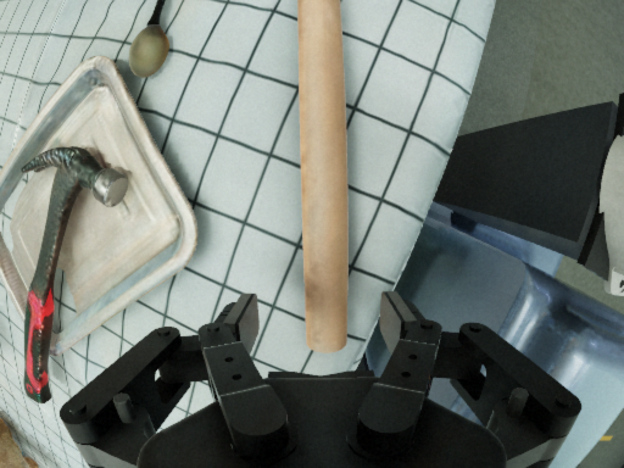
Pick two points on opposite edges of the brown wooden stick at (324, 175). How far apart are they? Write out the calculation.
Actual size ≈ 2.6 cm
Edge pixels: (301, 177), (347, 175)
Size in the image = √((347 - 301)² + (177 - 175)²) = 46 px
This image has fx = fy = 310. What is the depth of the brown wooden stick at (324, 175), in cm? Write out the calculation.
Depth = focal length × actual size / size in the image = 310 × 2.6 / 46 = 17.5 cm
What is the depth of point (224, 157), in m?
0.19
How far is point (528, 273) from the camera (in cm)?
25.7
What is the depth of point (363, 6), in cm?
16.6
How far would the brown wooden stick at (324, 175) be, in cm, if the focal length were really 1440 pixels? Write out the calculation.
Depth = focal length × actual size / size in the image = 1440 × 2.6 / 46 = 81.4 cm
